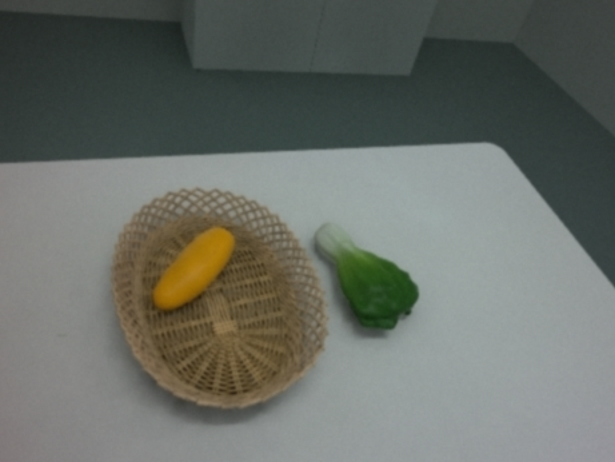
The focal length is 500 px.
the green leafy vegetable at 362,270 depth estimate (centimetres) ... 63.2
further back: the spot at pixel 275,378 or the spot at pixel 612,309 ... spot at pixel 612,309
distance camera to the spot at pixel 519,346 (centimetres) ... 66.6
